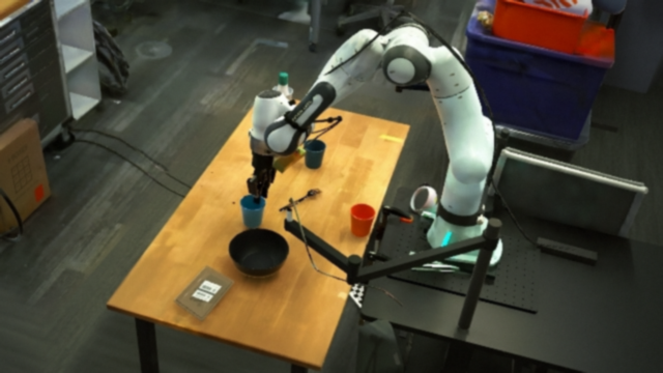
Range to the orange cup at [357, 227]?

Somewhere near 216 cm.

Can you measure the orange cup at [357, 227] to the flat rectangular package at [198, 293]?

Estimated: 53 cm.

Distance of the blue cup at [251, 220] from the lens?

It's roughly 215 cm from the lens.

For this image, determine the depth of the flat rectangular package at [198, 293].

Approximately 193 cm.

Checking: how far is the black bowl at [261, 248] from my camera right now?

Looks like 210 cm.

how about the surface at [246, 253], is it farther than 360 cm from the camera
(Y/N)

N

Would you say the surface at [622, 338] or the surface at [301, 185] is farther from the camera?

The surface at [301, 185] is farther.

